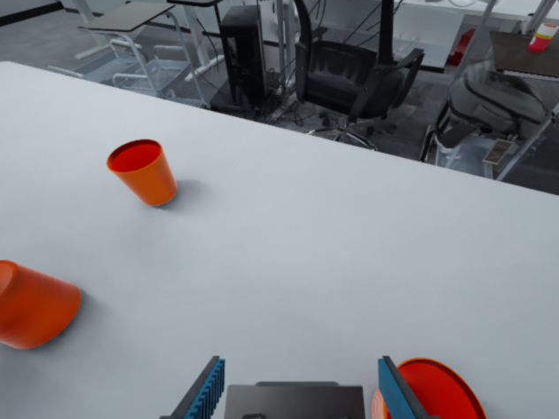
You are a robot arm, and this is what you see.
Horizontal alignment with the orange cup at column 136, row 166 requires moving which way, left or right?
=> left
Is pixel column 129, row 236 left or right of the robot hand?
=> left
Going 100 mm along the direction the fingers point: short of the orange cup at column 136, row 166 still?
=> yes
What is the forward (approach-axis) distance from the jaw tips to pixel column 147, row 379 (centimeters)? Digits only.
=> 10.9
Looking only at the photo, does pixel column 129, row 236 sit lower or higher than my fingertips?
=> higher
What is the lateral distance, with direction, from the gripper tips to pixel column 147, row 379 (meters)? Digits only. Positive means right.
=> -0.149
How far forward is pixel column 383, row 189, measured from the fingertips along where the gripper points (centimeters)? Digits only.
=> 25.0
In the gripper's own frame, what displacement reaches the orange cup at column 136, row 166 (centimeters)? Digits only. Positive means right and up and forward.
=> [-24.9, 15.8, 22.1]
